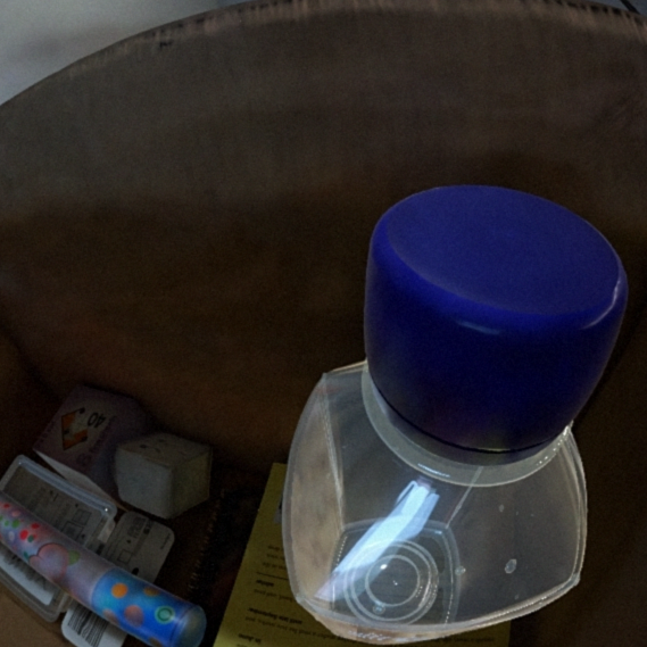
Q1. From the camera's point of view, which is nearer: point 239,92 or point 101,421?
A1. point 239,92

Q2. How far back from the lens is the small whitish block seen at 165,482? Report lengths in cm.
A2. 19.5

Q3. Give me the range from the camera to point 174,473. Report lengths in cm.
A3. 19.7

Q4. Which is farther away in this picture, point 135,477 or point 606,200?
A4. point 135,477

Q5. How far is point 110,321 from where the picture was taken? Report lengths in cm.
A5. 18.6

Q6. Would you say point 602,496 lies more than 8 cm from where the camera is? Yes or no?
A6. Yes.

